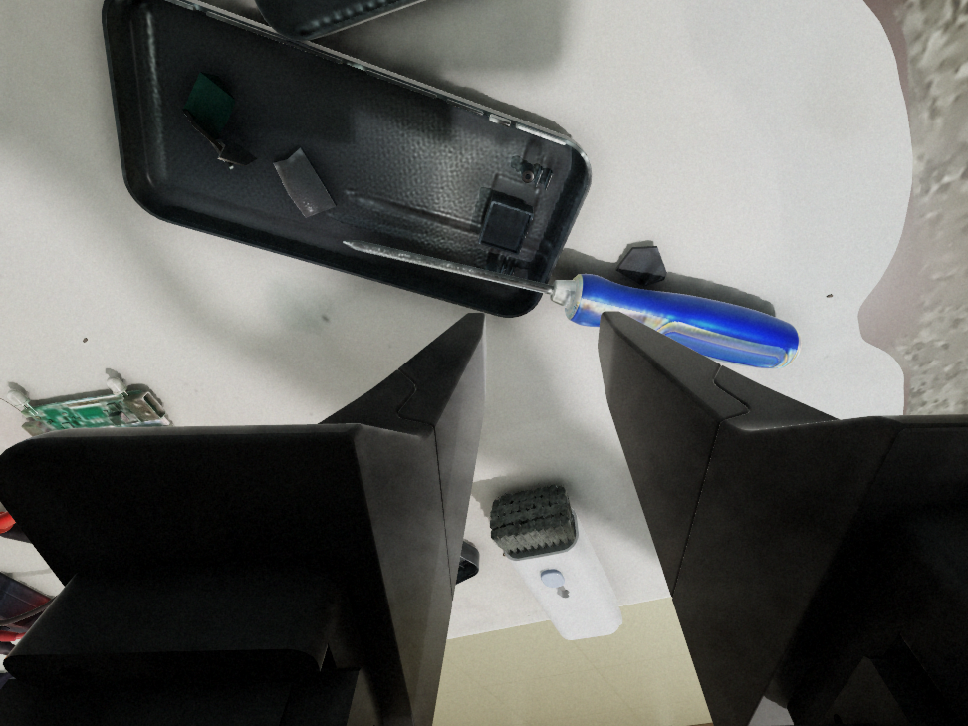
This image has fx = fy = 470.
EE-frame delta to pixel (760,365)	3.5 inches to the right; 1.8 inches down; 2.1 inches forward
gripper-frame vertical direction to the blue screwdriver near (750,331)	down
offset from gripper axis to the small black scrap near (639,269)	1.7 inches to the right; 0.5 inches down
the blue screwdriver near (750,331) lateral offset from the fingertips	3.2 inches to the right
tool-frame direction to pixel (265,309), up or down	down
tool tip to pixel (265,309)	5.3 inches
